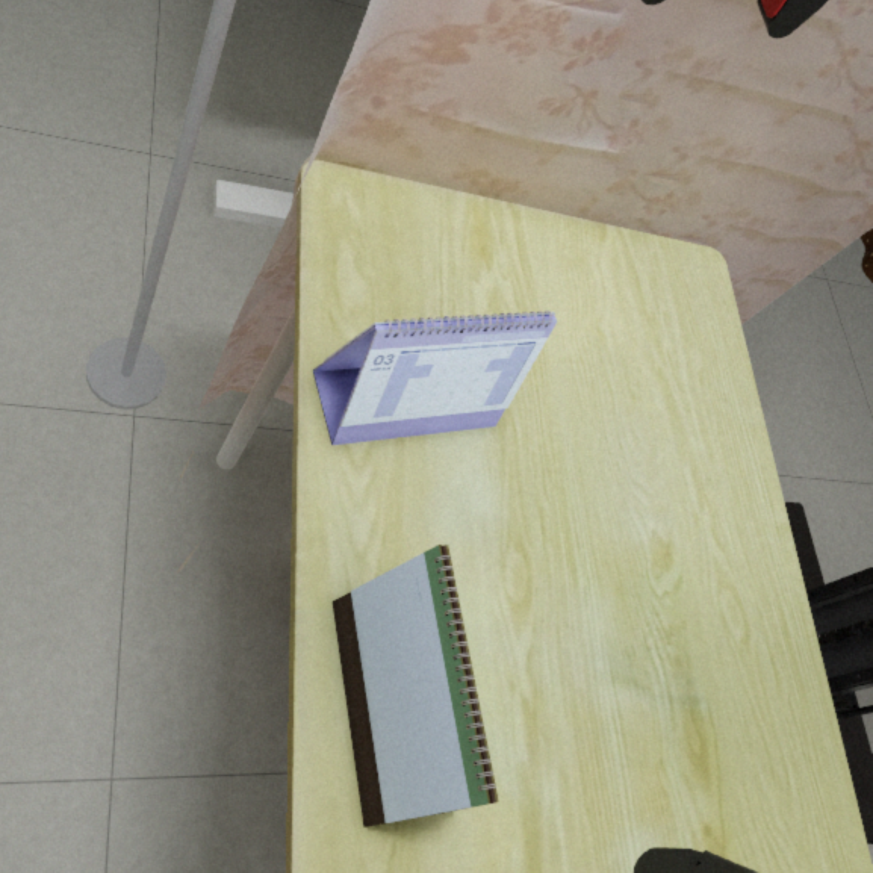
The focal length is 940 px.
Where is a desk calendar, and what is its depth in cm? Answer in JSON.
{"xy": [415, 608], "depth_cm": 76.5}
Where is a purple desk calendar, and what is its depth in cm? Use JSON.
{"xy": [462, 371], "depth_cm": 91.7}
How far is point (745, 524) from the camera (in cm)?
109.0
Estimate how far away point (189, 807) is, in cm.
142.8
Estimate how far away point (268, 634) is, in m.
1.59
